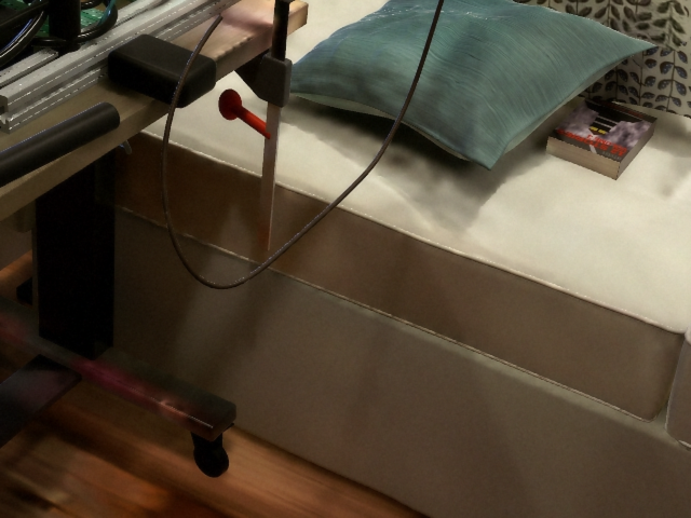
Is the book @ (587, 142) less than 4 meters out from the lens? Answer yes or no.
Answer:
Yes
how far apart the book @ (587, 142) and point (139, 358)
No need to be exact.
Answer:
0.7 meters
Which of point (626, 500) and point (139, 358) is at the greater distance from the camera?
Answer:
Point (139, 358)
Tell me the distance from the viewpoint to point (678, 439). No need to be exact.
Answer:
1.6 meters
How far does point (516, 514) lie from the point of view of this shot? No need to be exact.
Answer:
1.8 meters
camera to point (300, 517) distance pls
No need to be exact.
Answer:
1.9 meters
